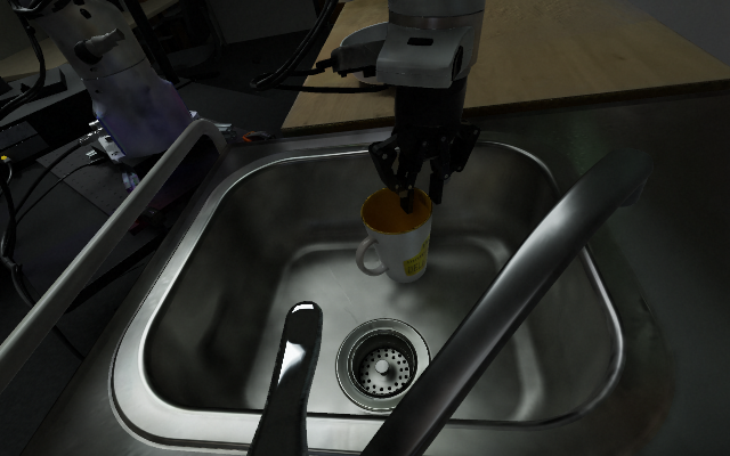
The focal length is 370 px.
### Depth of the sink strainer at x=382, y=351 minus depth of the faucet at x=428, y=396? I need it in centimeters. A rough figure will do.
Roughly 29 cm.

### Depth of point x=334, y=350 from the viewer? I need it in centimeters. A rough figure will do.
Roughly 47 cm.

### How much distance separates the camera from point x=415, y=63? I need it in centimeters. A rough figure will do.
Roughly 29 cm.

### Give me the range from the camera to point x=497, y=361. I need it in centimeters. A rough figure will do.
Roughly 42 cm.

